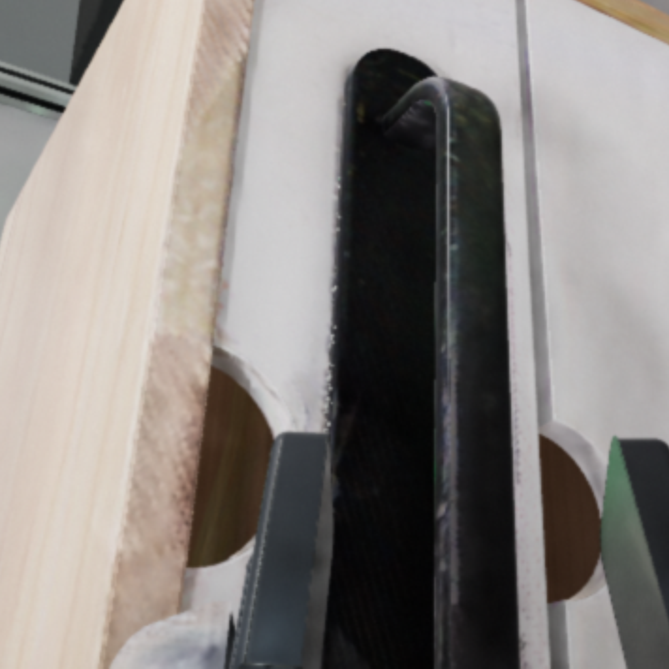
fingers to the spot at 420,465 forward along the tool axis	2.1 inches
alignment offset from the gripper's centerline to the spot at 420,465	Left 0.4 inches, down 1.7 inches
